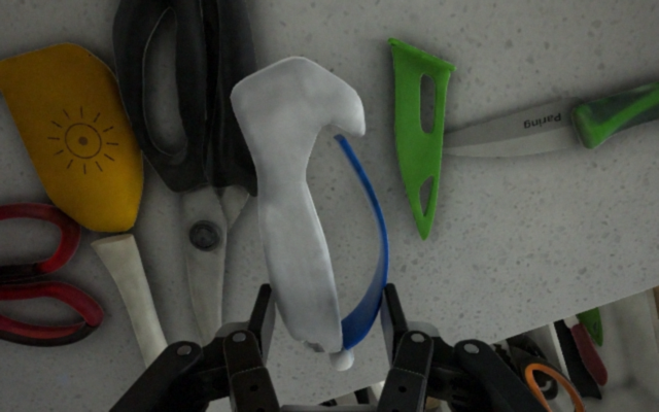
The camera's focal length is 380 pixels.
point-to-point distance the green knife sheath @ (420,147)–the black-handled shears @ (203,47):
12.1 centimetres
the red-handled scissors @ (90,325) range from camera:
23.8 centimetres
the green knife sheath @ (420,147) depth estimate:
20.4 centimetres
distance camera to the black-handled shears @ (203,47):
18.7 centimetres
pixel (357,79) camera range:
20.3 centimetres
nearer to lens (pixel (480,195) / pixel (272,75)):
pixel (272,75)
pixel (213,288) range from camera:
23.4 centimetres
